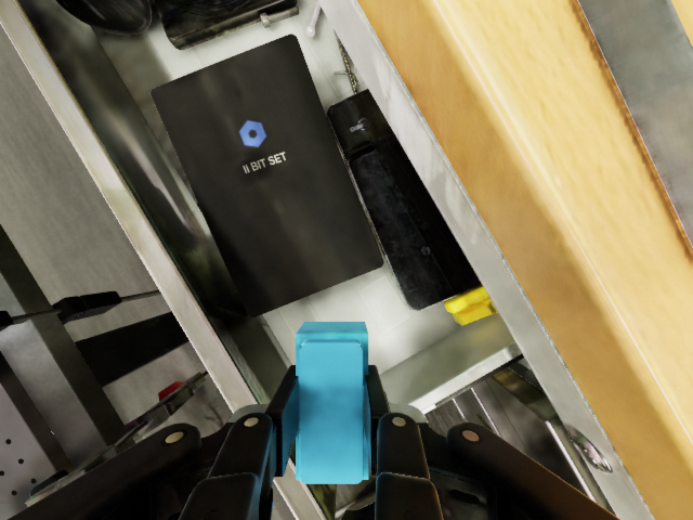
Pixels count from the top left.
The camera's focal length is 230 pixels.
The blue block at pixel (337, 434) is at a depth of 0.096 m.
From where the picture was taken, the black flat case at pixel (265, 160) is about 0.190 m away.
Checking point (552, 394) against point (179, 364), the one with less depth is point (552, 394).
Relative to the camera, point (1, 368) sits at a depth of 0.257 m.
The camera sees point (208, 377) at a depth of 1.050 m.
